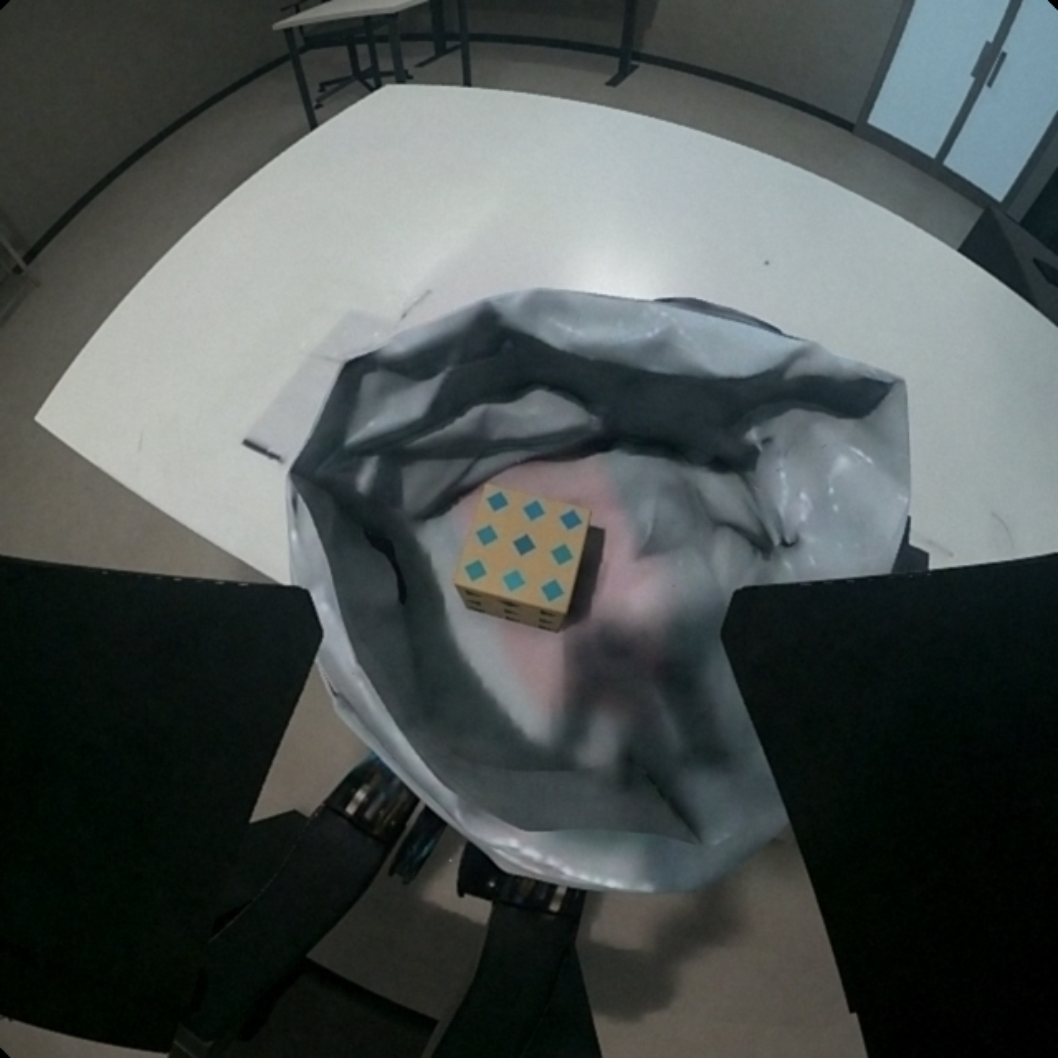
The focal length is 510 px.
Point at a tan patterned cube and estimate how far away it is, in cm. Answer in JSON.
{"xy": [539, 574], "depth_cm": 25.0}
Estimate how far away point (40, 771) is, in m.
0.025
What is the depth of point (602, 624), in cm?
28.9
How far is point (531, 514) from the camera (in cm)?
26.1
